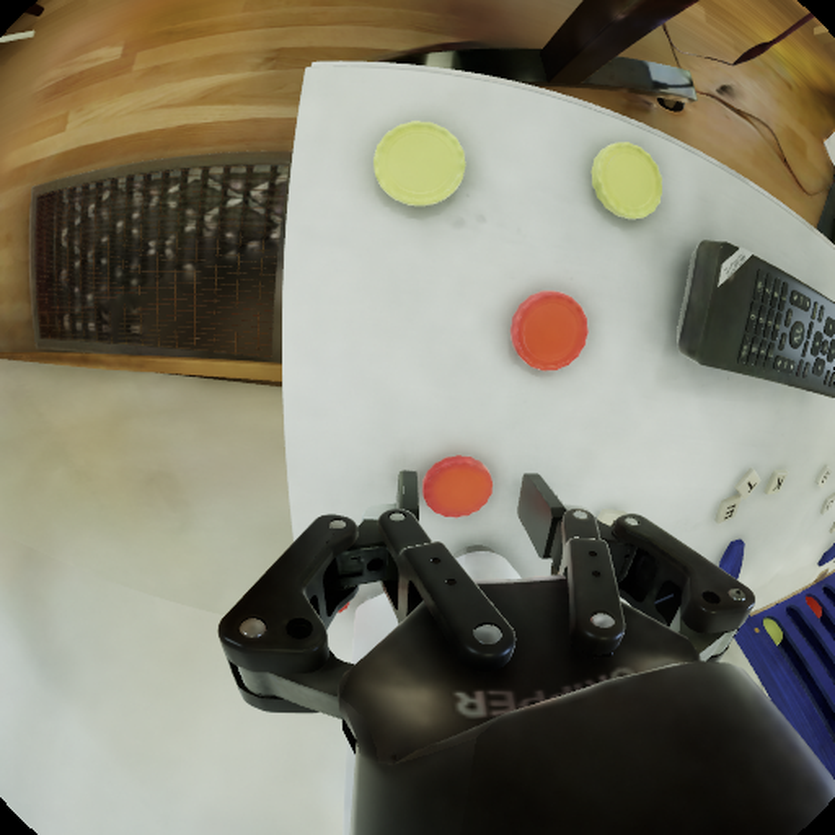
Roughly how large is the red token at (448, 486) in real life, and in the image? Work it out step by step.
Real size ≈ 3.2 cm
Edge pixels: (422, 486), (492, 486)
Size in pixels = 492 − 422 = 70 px
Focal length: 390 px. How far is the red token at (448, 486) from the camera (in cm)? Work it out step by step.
Distance = focal length × real size ÷ size in pixels = 390 × 3.2 ÷ 70 = 17.8 cm
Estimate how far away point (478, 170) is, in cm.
12.2
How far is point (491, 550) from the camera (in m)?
0.20
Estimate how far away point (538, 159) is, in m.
0.12
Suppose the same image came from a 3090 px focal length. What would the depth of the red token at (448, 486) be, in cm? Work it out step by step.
Distance = focal length × real size ÷ size in pixels = 3090 × 3.2 ÷ 70 = 141.3 cm
